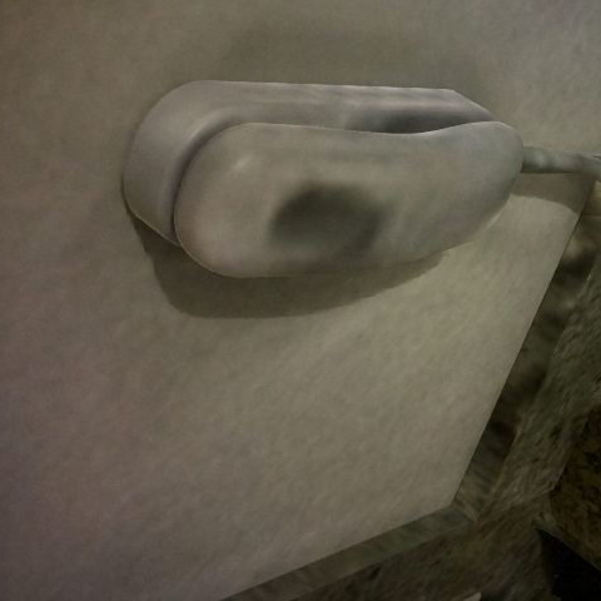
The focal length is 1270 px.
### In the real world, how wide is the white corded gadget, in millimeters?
59mm

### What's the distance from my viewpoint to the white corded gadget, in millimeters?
513mm

